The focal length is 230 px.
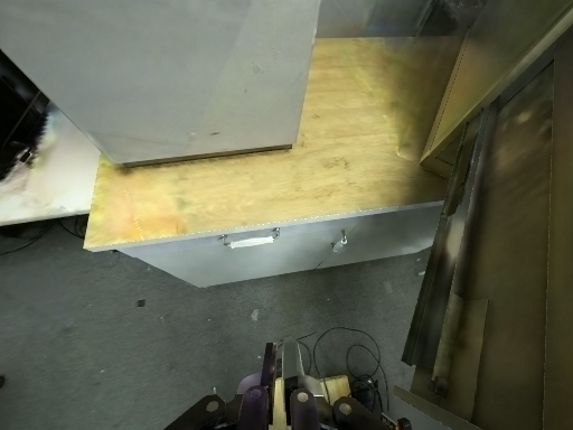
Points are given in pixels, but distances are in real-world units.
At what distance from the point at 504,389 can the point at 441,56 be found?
98.5 centimetres

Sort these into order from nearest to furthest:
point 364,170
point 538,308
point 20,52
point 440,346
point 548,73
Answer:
1. point 538,308
2. point 440,346
3. point 20,52
4. point 548,73
5. point 364,170

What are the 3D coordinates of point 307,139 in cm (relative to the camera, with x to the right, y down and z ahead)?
(5.3, -19.3, 58.8)

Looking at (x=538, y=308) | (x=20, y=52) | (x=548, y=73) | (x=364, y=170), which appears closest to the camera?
(x=538, y=308)

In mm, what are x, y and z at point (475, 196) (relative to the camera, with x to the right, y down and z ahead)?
(265, -26, 324)

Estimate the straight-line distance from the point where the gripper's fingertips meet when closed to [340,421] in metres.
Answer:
0.069

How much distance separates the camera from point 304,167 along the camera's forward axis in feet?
1.809

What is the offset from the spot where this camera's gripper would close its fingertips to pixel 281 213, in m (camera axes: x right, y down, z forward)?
(-0.008, -0.100, 0.337)

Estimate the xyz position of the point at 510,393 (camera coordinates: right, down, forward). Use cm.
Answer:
(16.5, 13.1, 17.0)

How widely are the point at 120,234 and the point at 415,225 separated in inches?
33.06

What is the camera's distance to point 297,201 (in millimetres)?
512

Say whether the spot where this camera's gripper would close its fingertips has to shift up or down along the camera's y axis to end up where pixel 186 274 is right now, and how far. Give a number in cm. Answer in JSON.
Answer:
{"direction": "down", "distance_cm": 12.8}

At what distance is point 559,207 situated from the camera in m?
0.201

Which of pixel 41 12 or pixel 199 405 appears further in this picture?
pixel 41 12

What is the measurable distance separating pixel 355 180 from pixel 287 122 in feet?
0.693

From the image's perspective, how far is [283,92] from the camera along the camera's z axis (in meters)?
0.394

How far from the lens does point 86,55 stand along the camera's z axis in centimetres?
28.7

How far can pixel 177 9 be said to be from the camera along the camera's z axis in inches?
10.45

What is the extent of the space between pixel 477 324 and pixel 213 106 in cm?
45.5

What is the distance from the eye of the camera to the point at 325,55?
0.742m

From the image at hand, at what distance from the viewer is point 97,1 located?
0.246 m

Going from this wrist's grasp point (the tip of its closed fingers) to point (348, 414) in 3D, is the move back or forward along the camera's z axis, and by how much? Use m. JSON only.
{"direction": "back", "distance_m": 0.061}

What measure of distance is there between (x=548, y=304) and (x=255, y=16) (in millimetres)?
408

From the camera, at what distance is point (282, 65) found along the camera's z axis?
35.2cm

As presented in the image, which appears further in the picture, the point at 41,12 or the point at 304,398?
the point at 41,12

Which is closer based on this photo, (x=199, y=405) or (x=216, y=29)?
(x=199, y=405)

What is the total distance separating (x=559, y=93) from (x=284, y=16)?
34.3 centimetres
